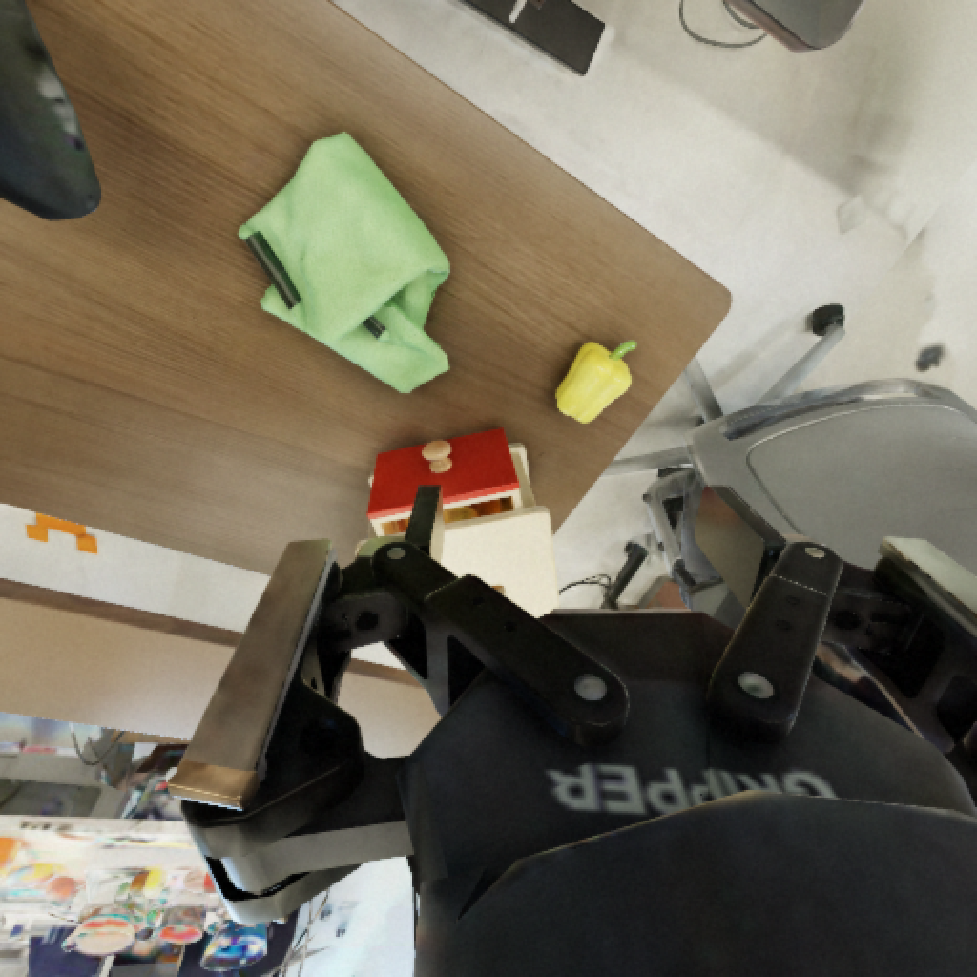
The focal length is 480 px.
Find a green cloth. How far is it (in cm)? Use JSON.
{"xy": [310, 247], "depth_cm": 31.5}
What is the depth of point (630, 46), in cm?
83.8
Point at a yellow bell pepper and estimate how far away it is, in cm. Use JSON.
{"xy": [603, 369], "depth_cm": 36.6}
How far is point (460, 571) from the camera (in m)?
0.379
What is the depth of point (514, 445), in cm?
44.1
